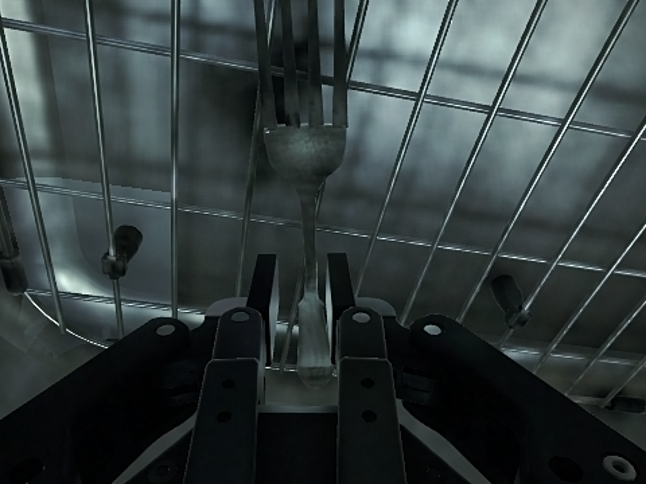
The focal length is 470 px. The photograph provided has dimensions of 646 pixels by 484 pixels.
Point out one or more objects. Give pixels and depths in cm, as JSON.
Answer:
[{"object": "sink grid", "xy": [502, 291], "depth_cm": 23.7}, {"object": "fork", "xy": [302, 163], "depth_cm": 17.0}]

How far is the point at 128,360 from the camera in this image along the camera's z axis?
109mm

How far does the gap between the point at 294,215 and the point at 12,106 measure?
4.57 inches

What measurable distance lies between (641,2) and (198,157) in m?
0.176

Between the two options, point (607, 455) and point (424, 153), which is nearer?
point (607, 455)

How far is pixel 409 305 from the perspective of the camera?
0.220 metres

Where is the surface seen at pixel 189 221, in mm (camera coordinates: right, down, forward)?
(-63, -10, 217)

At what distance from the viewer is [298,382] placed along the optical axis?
0.258m

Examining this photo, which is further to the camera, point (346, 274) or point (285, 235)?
point (285, 235)

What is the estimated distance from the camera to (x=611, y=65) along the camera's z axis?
184 millimetres

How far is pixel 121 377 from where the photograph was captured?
10.6 centimetres

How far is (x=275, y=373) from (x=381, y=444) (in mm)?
181

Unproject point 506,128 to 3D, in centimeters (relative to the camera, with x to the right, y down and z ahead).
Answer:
(7.6, -4.7, 19.7)

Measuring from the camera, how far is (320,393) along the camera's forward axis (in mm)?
258

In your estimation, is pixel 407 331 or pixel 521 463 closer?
pixel 521 463

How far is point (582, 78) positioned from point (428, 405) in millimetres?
143

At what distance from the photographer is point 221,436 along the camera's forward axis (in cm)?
8.5

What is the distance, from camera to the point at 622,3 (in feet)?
0.561
